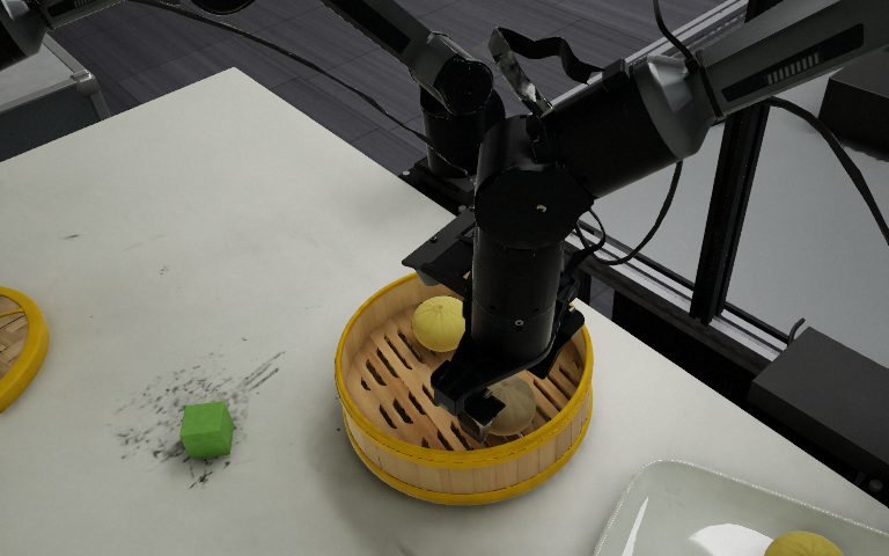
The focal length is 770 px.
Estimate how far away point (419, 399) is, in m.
0.654
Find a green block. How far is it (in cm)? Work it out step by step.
Position in the image: (207, 421)
Edge pixels: (203, 403), (210, 457)
Size in the image = sqrt((210 - 203)^2 + (457 - 403)^2) = 54 px
Real size: about 4.7 cm
Distance = focal length * real size / size in the image = 770 * 4.7 / 54 = 67.0 cm
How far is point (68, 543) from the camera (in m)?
0.610
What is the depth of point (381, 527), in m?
0.598
